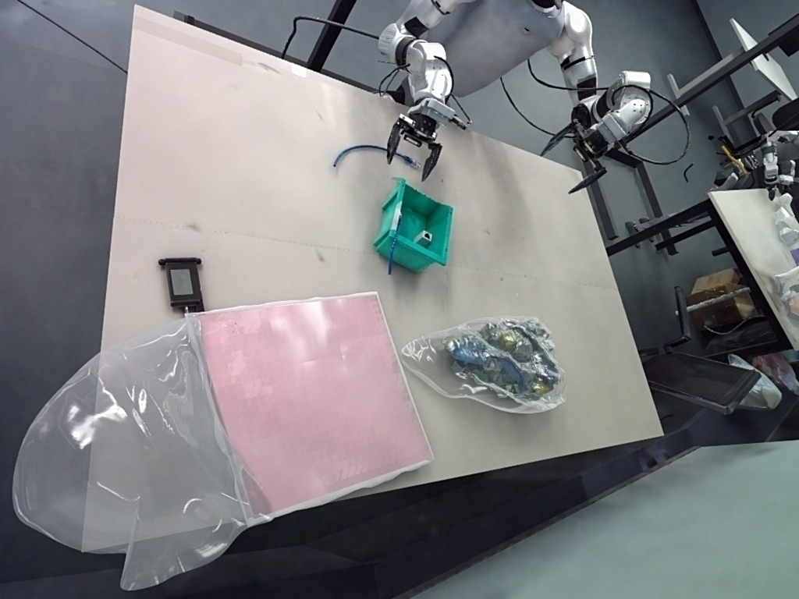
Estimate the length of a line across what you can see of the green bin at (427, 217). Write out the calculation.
Real size ≈ 13.0 cm
Opposite edges: (383, 218), (450, 234)
Size in pixels = √((450 - 383)² + (234 - 218)²) = 69 px
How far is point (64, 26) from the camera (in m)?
1.432
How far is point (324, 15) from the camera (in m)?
2.164
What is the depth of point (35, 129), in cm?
127.8
